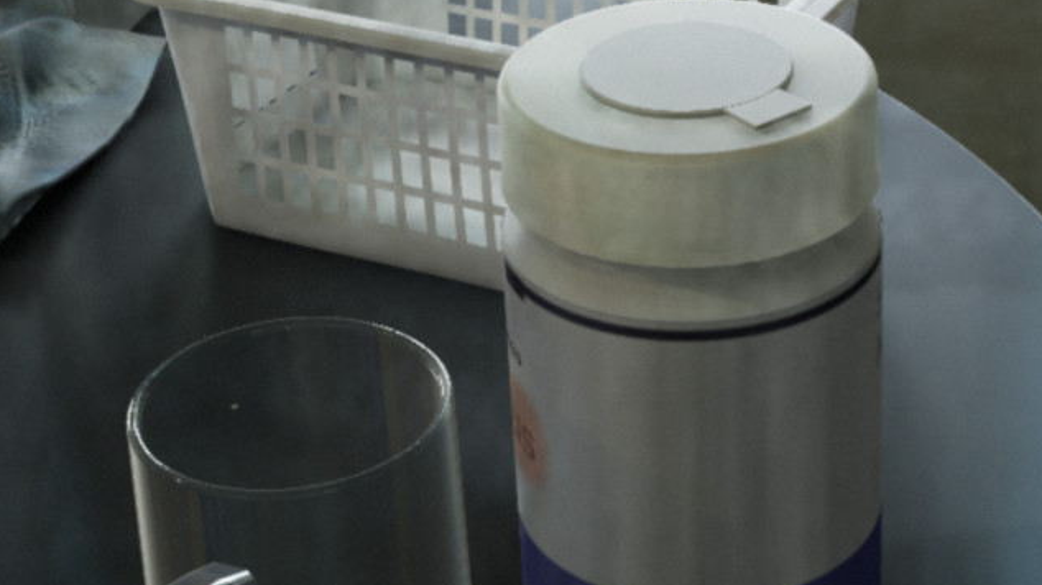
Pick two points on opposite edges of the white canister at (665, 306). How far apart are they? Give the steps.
Physical size ≈ 10.6 cm
Endpoints: (506, 312), (882, 300)
Size in the image = √((882 - 506)² + (312 - 300)²) = 376 px
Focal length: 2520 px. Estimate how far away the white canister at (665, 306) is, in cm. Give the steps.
Depth = focal length × physical size / size in the image = 2520 × 10.6 / 376 = 71.0 cm
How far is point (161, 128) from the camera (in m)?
1.159
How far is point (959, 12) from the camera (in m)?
1.724
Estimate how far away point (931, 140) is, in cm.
110.8
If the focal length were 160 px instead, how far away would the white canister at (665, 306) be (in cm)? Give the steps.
Depth = focal length × physical size / size in the image = 160 × 10.6 / 376 = 4.5 cm
